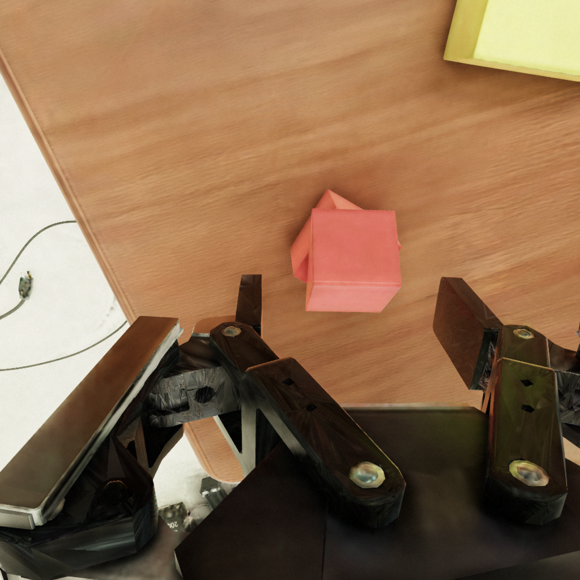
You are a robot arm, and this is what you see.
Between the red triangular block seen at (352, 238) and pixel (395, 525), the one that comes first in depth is pixel (395, 525).
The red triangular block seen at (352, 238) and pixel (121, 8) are one hundred eleven millimetres apart.
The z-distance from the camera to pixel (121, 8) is one hundred sixty-two millimetres.
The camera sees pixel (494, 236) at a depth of two hundred four millimetres.
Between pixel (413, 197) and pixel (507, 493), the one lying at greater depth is pixel (413, 197).
